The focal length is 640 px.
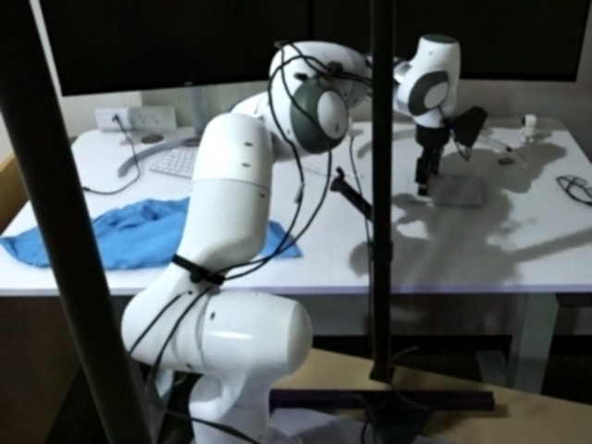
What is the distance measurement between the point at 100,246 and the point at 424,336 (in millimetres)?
1327

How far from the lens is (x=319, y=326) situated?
7.446ft

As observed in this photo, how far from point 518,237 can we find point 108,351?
3.400ft

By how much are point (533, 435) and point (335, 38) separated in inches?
38.19

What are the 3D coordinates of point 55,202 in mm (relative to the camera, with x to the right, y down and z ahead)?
(-140, -12, 373)

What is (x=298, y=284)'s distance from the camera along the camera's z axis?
1209 millimetres

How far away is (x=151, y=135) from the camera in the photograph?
5.958 feet

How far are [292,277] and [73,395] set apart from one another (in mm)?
1368

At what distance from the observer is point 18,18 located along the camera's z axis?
0.32 m

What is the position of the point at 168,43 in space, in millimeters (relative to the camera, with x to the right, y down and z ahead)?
(-302, -423, 1522)

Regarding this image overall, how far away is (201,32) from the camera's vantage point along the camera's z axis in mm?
1517

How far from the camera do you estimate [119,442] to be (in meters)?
0.48

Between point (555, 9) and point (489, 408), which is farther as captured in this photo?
point (555, 9)

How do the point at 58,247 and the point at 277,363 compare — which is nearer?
the point at 58,247

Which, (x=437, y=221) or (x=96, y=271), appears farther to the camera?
(x=437, y=221)

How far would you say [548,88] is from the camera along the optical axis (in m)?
1.75

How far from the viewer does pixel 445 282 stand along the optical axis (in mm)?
1189

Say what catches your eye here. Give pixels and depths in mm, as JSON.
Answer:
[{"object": "flat trackpad", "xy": [452, 191], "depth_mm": 1443}, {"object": "white keyboard", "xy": [185, 167], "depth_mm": 1619}, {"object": "spectacles", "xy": [571, 178], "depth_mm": 1462}, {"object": "desk toy", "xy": [527, 131], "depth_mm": 1624}]
